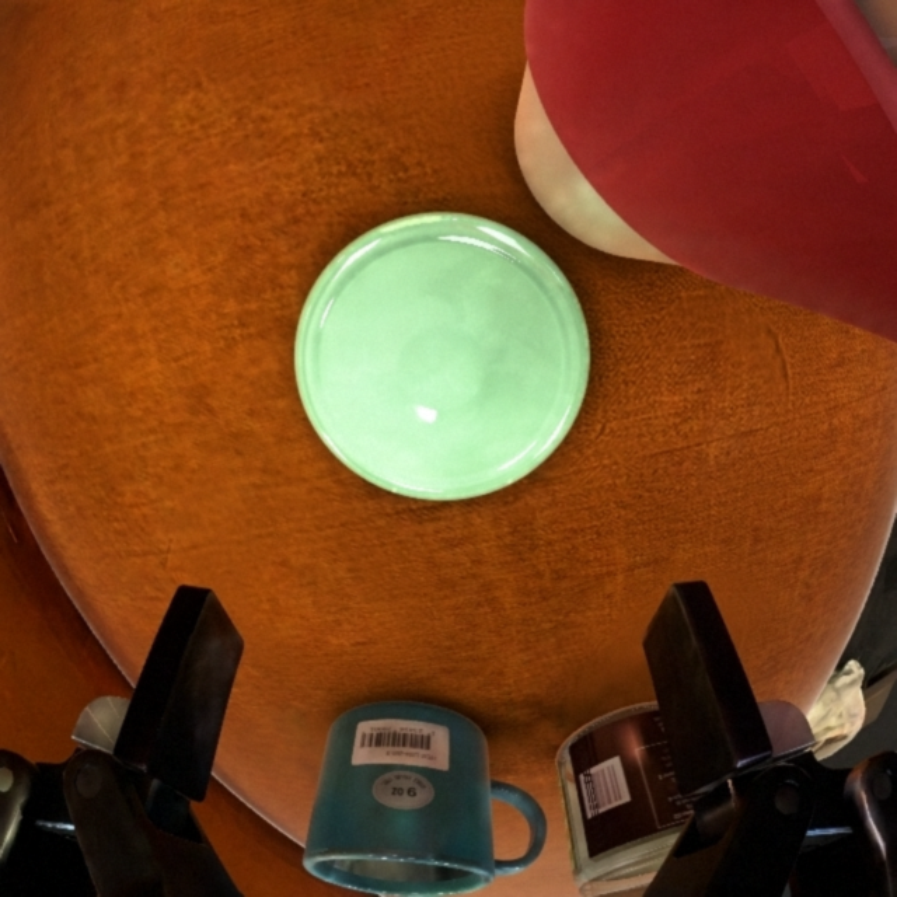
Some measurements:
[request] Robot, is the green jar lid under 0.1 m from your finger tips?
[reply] Yes
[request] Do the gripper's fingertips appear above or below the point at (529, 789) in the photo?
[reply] Above
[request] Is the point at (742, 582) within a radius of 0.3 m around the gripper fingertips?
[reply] Yes
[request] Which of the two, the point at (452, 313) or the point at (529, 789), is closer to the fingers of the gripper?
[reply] point at (452, 313)
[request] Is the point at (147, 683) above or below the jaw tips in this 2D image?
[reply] Below
